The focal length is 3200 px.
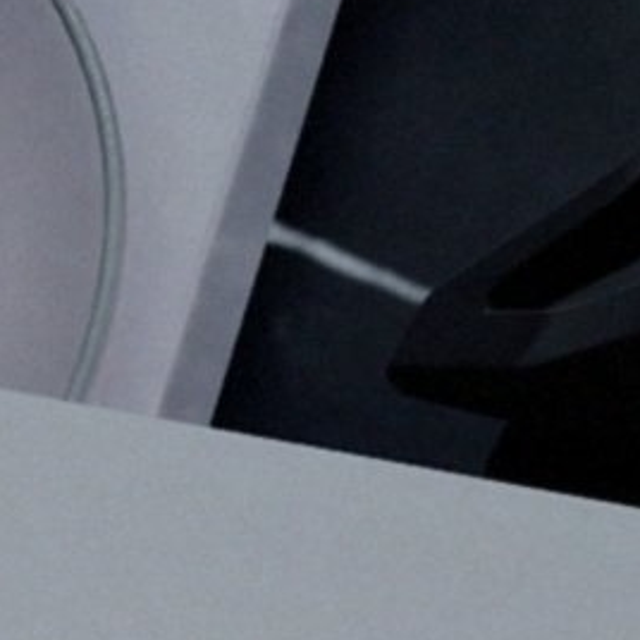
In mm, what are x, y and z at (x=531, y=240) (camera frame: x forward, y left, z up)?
(360, -24, 9)

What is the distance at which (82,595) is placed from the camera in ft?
0.60

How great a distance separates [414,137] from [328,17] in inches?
1.07

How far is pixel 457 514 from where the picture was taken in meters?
0.18

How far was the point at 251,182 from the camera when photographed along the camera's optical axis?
0.50 meters

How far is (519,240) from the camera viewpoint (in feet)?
1.19

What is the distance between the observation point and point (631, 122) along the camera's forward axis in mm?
561

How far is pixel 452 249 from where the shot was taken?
54.3 cm

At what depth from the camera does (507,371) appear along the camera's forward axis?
338mm

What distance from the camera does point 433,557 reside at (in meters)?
0.18

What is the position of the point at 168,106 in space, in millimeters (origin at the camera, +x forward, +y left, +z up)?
(499, 24, 33)

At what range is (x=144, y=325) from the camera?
18.48 inches

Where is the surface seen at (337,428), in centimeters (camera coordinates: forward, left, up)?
(51.7, -0.3, -1.8)
